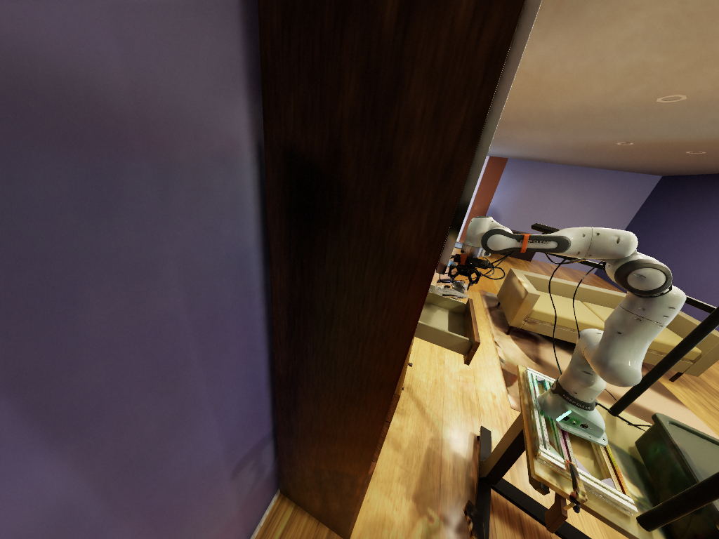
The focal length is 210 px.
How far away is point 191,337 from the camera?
0.411m

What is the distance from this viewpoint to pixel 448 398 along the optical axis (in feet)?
5.679

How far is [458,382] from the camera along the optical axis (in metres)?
1.881

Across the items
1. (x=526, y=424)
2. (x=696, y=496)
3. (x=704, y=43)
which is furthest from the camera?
(x=704, y=43)

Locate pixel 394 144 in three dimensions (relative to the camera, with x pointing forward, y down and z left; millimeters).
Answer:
(335, -200, -56)

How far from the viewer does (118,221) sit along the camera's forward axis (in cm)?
27.1

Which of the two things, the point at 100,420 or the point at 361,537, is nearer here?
the point at 100,420

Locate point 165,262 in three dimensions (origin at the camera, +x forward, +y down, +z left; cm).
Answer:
(33.4, -1.1, 31.1)

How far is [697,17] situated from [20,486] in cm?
253.9

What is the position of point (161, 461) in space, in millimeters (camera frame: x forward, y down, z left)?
(428, 395, 407)

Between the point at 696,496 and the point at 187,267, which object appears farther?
the point at 696,496

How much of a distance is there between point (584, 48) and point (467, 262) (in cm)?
160.7

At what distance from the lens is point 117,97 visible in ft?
0.795

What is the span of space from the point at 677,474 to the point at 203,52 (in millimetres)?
1694

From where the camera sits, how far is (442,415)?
1.598m

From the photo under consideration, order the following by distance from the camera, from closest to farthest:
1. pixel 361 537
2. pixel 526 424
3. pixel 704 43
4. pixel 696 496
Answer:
pixel 696 496, pixel 526 424, pixel 361 537, pixel 704 43

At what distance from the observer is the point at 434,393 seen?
69.05 inches

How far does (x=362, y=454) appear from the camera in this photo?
2.230 feet

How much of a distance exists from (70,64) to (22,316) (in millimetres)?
268

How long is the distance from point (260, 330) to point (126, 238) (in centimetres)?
38.2

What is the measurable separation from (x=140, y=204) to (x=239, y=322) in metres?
0.319

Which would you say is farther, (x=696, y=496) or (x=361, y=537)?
(x=361, y=537)

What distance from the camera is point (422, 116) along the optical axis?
308 mm
